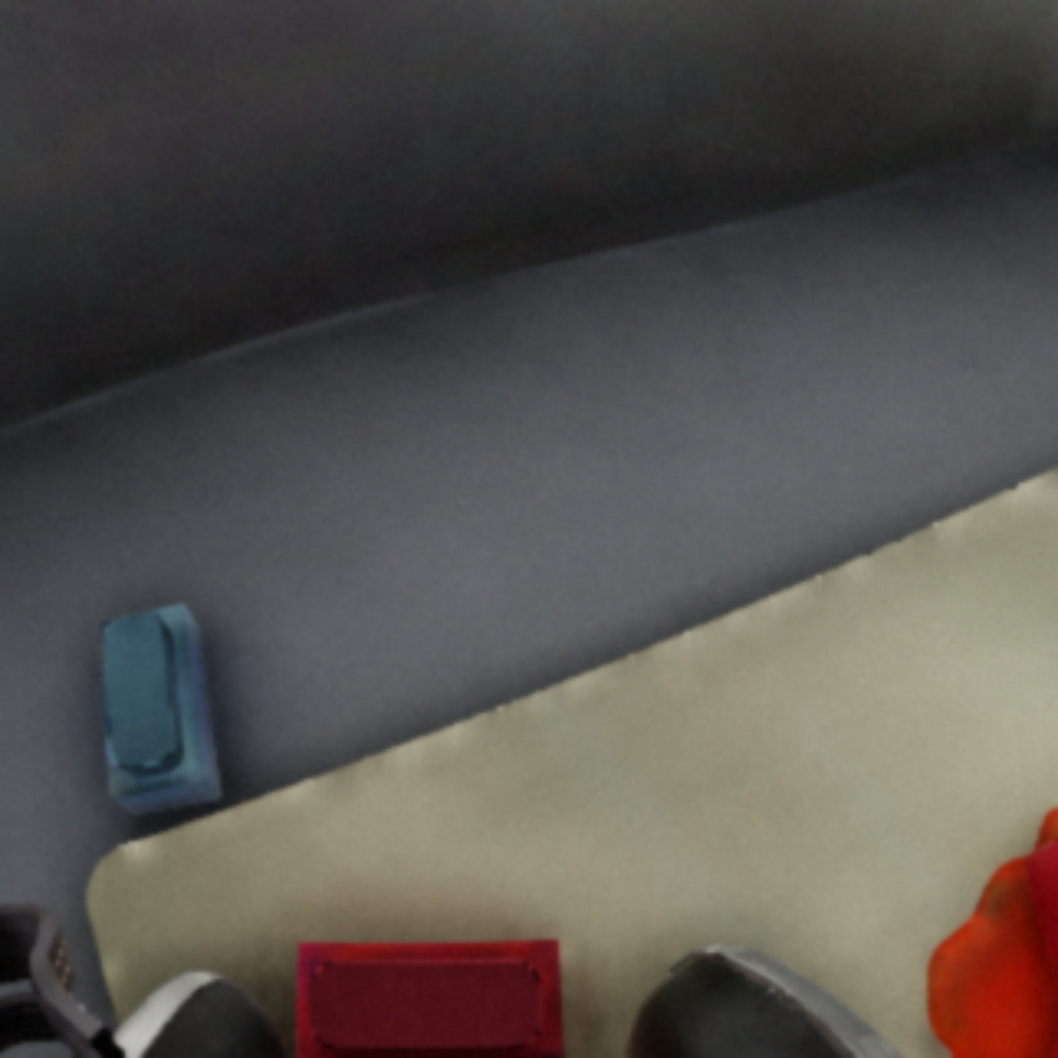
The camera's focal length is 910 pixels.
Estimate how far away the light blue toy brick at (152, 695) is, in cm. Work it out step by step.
Real size ≈ 3.2 cm
Endpoints: (142, 611), (167, 808)
Apparent size = √((167 - 142)² + (808 - 611)²) = 199 px
Depth = focal length × real size / apparent size = 910 × 3.2 / 199 = 14.6 cm
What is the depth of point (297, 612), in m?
0.158
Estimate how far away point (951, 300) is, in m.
0.194
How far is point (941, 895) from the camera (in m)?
0.119
